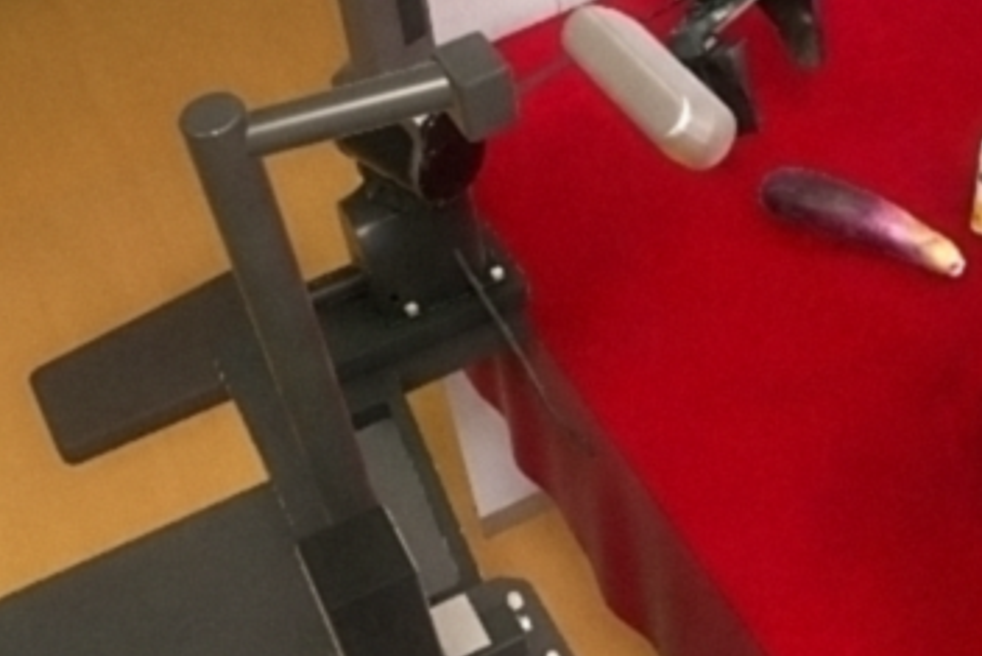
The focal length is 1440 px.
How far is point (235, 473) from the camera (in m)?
2.04
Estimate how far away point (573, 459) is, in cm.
112.8
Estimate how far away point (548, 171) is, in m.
1.20
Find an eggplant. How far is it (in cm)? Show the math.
Pixel: (804, 205)
Edge pixels: (761, 183), (956, 248)
Size in pixels = √((956 − 761)² + (248 − 183)²) = 206 px
True size ≈ 14.8 cm
Distance from the camera = focal length × true size ÷ size in pixels = 1440 × 14.8 ÷ 206 = 103.5 cm
